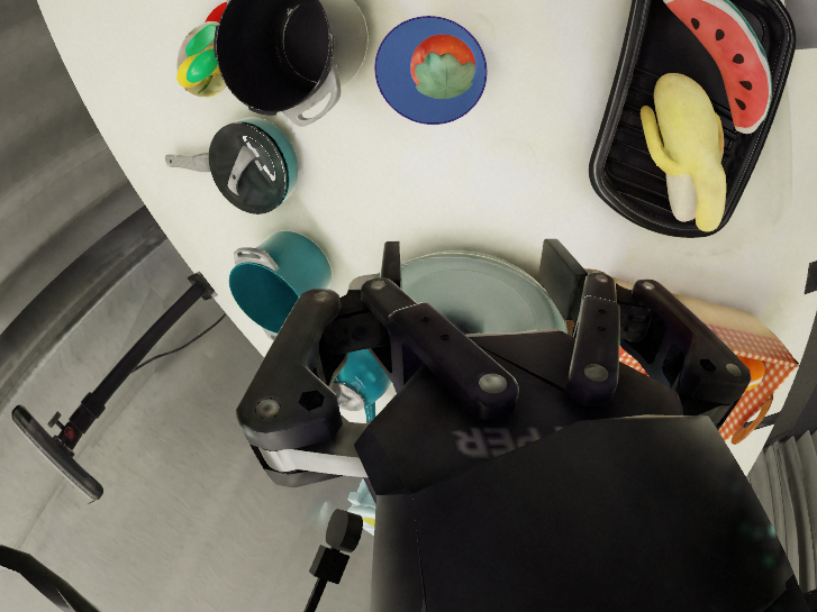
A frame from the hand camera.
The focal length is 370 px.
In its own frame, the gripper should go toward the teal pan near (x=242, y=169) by 20.2 centimeters to the left and 0.1 centimeters up.
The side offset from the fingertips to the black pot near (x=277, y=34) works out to 15.4 centimeters to the left.
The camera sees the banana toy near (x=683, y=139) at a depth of 19.7 centimeters.
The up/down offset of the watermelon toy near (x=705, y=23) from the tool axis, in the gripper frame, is 15.9 centimeters up.
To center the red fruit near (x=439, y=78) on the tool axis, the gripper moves 0.4 centimeters to the left and 8.3 centimeters up.
